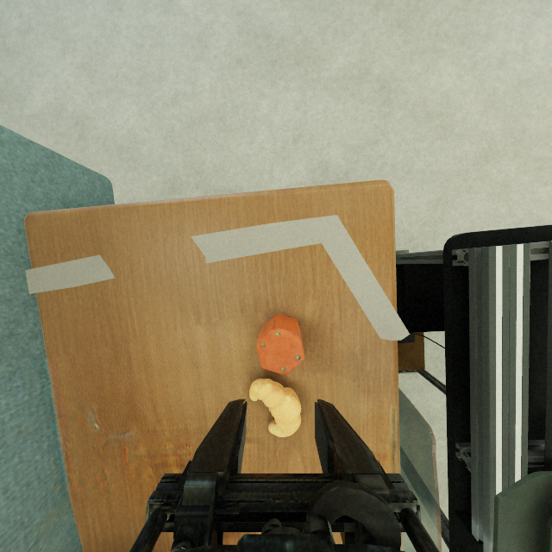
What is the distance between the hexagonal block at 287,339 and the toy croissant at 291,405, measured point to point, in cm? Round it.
~7 centimetres.

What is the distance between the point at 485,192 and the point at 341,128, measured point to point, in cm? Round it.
~74 centimetres.

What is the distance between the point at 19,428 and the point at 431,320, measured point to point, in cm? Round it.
~66 centimetres.

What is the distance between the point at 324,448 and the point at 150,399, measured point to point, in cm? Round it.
~21 centimetres.

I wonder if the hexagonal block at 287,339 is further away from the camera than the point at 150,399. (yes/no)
No.

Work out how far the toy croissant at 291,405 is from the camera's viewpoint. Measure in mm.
~162 millimetres.

